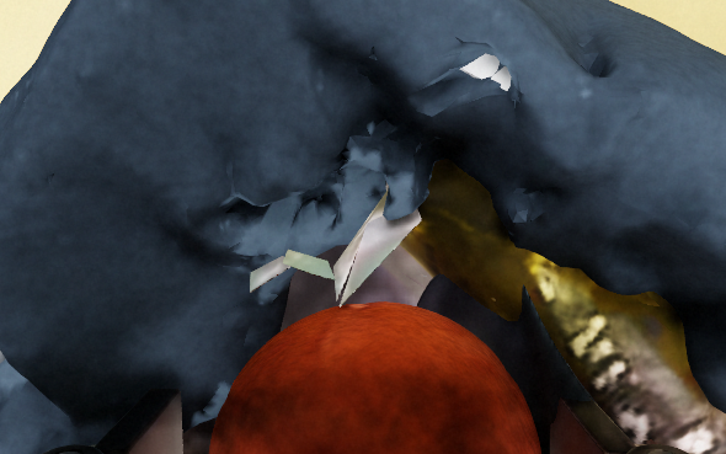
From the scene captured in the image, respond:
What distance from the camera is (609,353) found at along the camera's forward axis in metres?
0.16

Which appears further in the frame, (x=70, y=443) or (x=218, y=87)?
(x=70, y=443)

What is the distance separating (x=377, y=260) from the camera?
6.09 inches

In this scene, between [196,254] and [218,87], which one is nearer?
[218,87]

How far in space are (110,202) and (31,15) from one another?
191 millimetres

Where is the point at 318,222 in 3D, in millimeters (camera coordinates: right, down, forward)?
(-11, -1, 163)

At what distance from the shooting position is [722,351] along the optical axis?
0.15 metres

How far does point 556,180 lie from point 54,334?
0.337 feet

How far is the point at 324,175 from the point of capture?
5.91 inches

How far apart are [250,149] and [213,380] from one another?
0.06 m

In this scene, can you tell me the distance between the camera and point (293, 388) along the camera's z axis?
0.442ft

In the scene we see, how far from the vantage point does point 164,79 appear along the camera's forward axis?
13.0cm

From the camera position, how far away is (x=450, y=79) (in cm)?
12.8

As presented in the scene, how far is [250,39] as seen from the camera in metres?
0.13

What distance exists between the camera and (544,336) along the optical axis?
0.15m

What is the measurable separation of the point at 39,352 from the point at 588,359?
0.12 metres

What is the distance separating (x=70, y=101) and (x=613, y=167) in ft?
0.32

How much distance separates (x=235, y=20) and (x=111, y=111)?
29mm

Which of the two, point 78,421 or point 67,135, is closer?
point 67,135

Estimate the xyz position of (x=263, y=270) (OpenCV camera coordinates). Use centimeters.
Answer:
(-2.2, 1.0, 15.4)

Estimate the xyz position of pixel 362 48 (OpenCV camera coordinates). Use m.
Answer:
(0.000, -0.032, 0.126)
